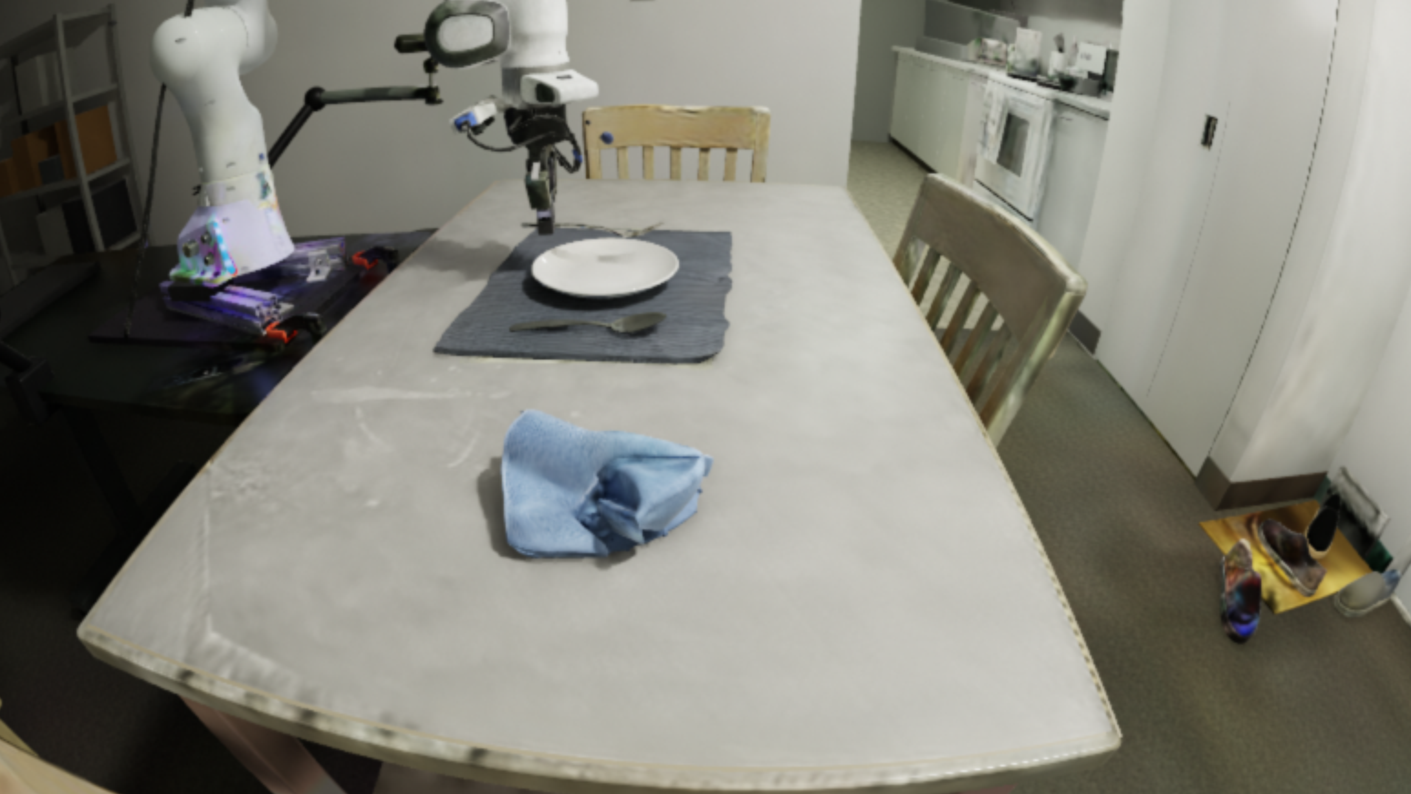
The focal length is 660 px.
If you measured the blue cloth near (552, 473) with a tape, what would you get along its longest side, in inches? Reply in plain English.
My estimate is 5.7in.

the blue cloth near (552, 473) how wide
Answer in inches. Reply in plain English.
Roughly 3.9in.

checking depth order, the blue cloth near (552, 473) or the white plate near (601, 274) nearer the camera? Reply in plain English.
The blue cloth.

